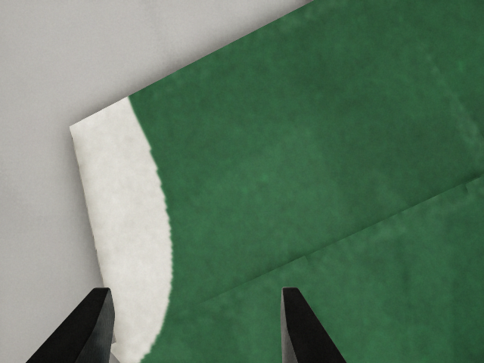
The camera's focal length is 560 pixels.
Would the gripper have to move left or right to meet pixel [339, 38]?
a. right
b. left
a
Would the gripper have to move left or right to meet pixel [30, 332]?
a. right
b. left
b
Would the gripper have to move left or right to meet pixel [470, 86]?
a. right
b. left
a
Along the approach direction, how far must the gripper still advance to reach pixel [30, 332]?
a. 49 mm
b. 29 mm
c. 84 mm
a
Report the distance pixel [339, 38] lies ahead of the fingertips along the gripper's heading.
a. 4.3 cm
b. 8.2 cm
b
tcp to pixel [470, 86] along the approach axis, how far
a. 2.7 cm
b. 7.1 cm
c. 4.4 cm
b
